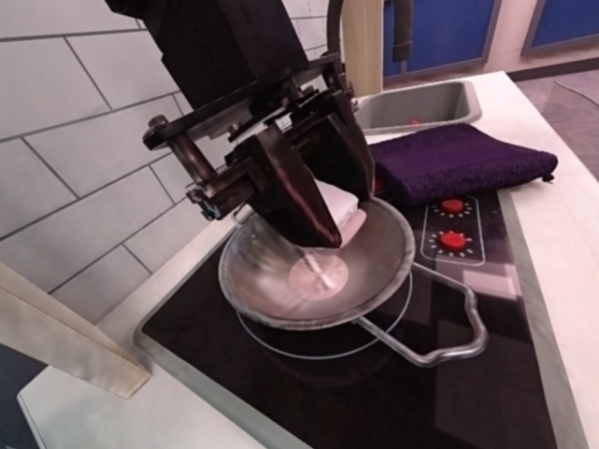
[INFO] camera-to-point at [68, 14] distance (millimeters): 120
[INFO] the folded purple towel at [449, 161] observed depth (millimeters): 170
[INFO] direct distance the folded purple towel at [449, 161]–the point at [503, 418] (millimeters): 152
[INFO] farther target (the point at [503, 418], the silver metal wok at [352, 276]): silver metal wok at [352, 276]
